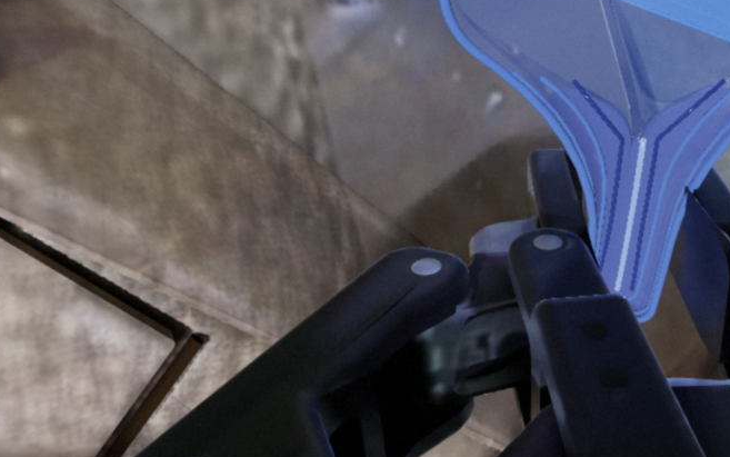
Q: I'd like the distance from the camera to pixel (x=100, y=396). (Unit: inches) Just the number.
A: 5.7
Q: Pixel (x=126, y=311) is how far from the camera? (Unit: inches) Just the number.
A: 5.6
Q: Can you tell me whether pixel (x=563, y=348) or pixel (x=1, y=313) is closer to the camera?
A: pixel (x=563, y=348)
